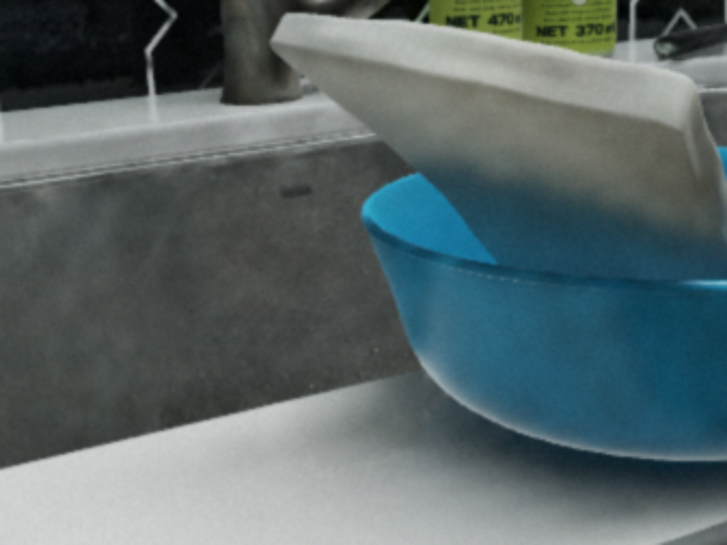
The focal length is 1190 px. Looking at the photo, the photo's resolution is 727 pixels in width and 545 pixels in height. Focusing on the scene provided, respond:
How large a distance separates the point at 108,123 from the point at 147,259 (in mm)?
83

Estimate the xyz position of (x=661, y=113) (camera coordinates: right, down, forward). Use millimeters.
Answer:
(39, -21, 160)

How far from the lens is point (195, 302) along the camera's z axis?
69.1 cm

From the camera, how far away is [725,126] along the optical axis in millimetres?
859

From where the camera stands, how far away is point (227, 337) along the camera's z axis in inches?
27.78

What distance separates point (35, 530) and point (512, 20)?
0.648m

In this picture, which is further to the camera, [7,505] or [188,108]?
[188,108]

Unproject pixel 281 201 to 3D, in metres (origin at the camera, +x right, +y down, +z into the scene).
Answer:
(-0.049, -0.043, 0.709)

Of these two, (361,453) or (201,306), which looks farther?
(201,306)

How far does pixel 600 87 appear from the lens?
167 millimetres

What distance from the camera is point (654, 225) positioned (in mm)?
193

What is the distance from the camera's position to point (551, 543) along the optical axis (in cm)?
19.2

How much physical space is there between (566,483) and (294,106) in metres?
0.523

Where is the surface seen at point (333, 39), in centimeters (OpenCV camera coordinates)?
(-0.5, -3.9, 19.5)

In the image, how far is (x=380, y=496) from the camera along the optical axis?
0.688 ft

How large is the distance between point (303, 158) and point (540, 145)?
1.755 ft

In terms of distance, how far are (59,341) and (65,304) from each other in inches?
0.82

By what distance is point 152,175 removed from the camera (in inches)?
26.20

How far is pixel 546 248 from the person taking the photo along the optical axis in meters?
0.240
